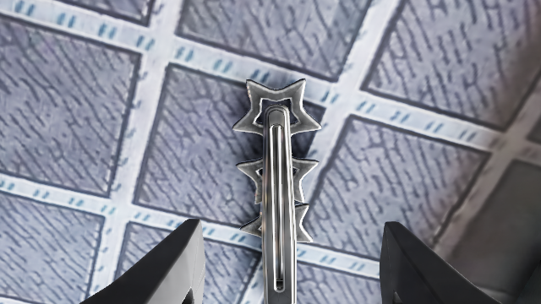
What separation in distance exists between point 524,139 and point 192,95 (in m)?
0.074

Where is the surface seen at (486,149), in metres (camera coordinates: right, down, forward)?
(0.049, 0.000, 0.123)

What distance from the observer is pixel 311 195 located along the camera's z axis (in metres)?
0.129

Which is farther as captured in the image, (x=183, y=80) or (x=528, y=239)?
(x=528, y=239)

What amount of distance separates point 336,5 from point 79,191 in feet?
0.238

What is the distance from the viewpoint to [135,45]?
0.363ft

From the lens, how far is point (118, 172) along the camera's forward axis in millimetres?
125

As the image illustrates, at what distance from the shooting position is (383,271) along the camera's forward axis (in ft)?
0.374

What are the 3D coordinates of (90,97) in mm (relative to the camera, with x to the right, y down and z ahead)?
(-39, -12, 117)

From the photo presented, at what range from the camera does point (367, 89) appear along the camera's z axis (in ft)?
0.378

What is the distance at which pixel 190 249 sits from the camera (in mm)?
102

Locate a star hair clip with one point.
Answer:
[280,274]

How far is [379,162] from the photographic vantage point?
4.90 inches

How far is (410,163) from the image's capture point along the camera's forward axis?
12.5cm

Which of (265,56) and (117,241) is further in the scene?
(117,241)

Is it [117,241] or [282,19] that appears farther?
[117,241]

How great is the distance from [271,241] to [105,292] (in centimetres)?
5.5
